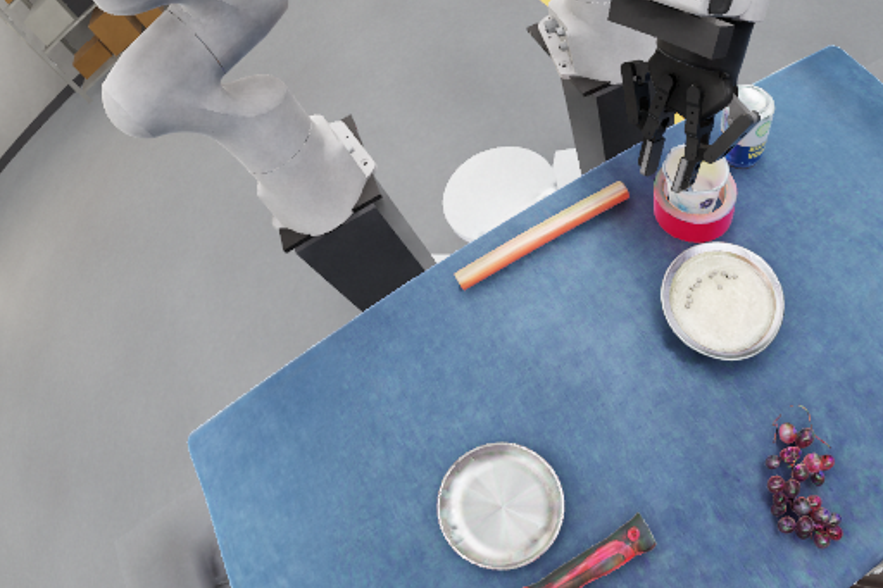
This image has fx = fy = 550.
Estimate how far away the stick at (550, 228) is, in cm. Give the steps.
Actual size ≈ 23.7 cm
Edge pixels: (458, 281), (625, 187)
Size in the image = √((625 − 458)² + (281 − 187)²) = 192 px
Depth = focal length × actual size / size in the image = 550 × 23.7 / 192 = 67.9 cm
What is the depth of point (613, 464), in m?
0.57
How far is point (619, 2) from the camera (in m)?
0.35
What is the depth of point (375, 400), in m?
0.65
